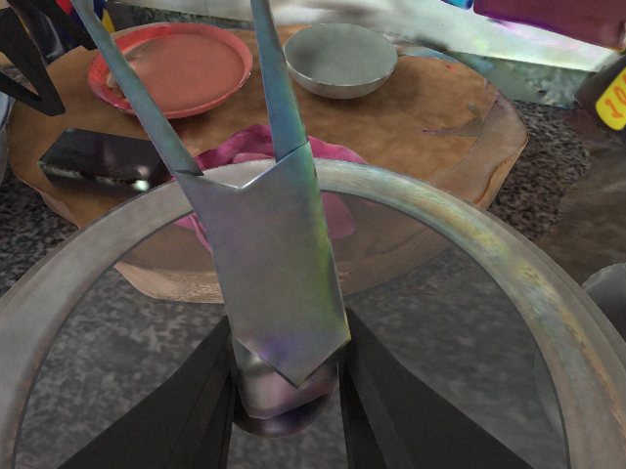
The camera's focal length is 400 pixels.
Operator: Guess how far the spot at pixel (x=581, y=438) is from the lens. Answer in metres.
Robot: 0.114 metres
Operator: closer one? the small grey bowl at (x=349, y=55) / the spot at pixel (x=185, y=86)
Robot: the spot at pixel (x=185, y=86)
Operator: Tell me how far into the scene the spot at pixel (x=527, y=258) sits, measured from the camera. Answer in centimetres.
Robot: 15.9 centimetres
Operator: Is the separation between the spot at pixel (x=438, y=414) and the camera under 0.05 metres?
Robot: no
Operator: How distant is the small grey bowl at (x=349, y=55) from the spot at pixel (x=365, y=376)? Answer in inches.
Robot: 19.9 inches
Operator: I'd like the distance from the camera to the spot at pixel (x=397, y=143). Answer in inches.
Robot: 16.9 inches
